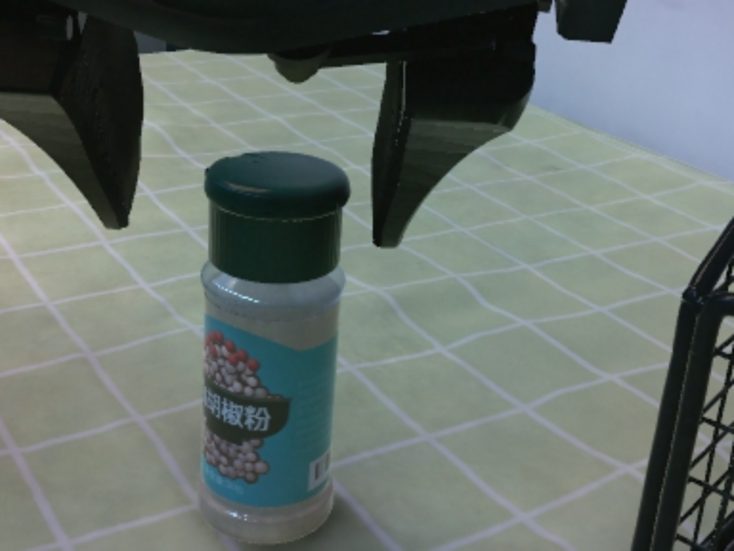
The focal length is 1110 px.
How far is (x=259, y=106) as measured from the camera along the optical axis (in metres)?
0.69

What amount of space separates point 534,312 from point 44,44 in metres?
0.27

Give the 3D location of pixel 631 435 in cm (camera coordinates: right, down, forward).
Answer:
(8.4, 5.1, 35.7)

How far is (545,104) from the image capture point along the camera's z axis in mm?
730

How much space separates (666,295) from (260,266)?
248 mm

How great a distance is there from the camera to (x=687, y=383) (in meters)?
0.19

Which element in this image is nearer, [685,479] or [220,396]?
[685,479]

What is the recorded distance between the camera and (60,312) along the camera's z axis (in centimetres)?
41.6

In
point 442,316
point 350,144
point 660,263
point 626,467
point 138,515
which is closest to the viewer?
point 138,515

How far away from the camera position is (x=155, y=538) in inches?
11.77

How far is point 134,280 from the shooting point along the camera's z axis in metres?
0.45

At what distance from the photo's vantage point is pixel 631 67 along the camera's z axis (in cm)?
66.3

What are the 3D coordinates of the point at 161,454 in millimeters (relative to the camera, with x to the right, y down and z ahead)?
(-62, 54, 332)

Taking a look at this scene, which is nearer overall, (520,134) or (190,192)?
(190,192)

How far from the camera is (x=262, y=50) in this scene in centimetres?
19.0

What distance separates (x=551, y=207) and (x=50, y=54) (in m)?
0.38

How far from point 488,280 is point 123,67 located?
0.25 metres
